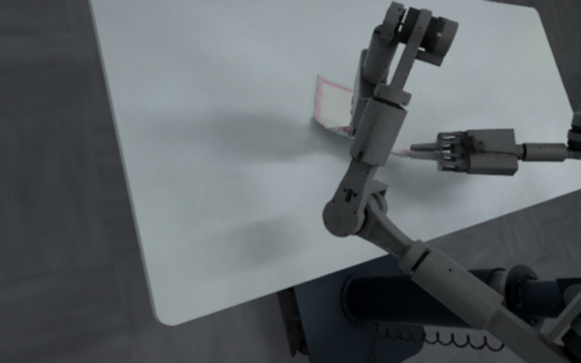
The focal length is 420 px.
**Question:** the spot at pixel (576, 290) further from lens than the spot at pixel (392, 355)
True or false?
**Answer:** False

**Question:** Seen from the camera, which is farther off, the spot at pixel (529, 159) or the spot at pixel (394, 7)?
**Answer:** The spot at pixel (529, 159)

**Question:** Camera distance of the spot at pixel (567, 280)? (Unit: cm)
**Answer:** 79.7 centimetres

